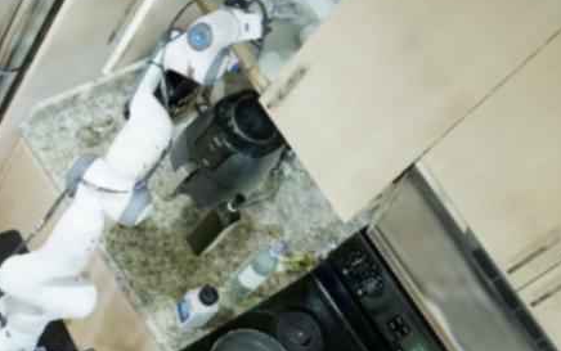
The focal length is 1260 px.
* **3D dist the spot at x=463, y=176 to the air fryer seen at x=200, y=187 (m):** 1.1
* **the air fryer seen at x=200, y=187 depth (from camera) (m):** 3.7
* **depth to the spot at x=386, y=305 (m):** 3.6
